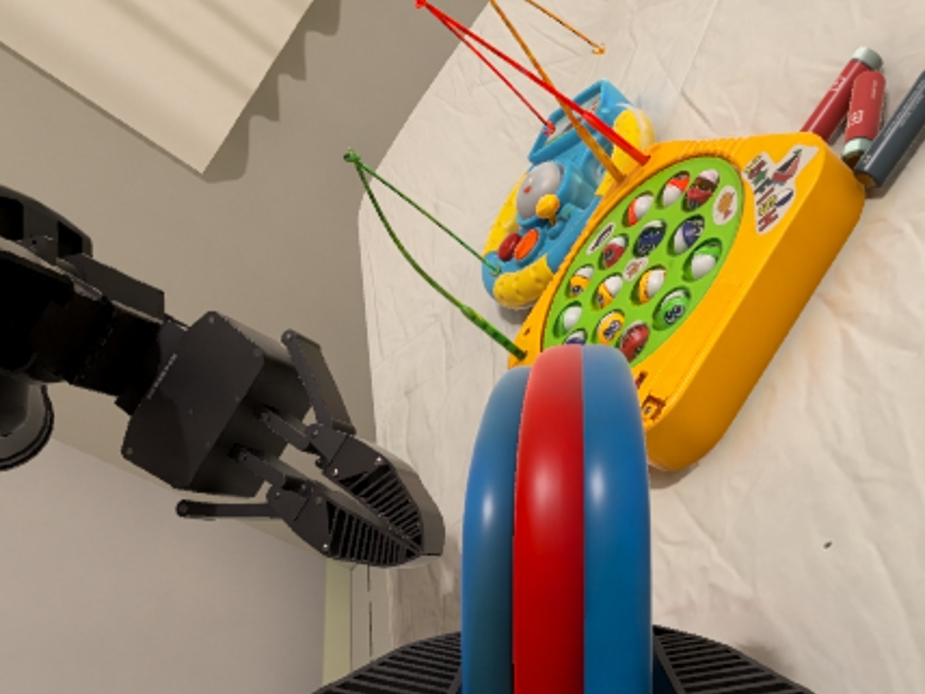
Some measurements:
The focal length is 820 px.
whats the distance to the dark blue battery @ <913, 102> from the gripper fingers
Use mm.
291

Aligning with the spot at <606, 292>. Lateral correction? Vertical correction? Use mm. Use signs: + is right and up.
+23, +103

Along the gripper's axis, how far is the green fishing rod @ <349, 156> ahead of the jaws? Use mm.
215

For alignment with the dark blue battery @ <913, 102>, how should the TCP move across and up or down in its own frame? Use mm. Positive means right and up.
+144, +173

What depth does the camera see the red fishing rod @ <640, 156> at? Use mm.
454

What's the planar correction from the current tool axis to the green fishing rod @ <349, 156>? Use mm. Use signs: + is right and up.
-95, +158

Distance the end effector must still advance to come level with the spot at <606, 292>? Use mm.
266

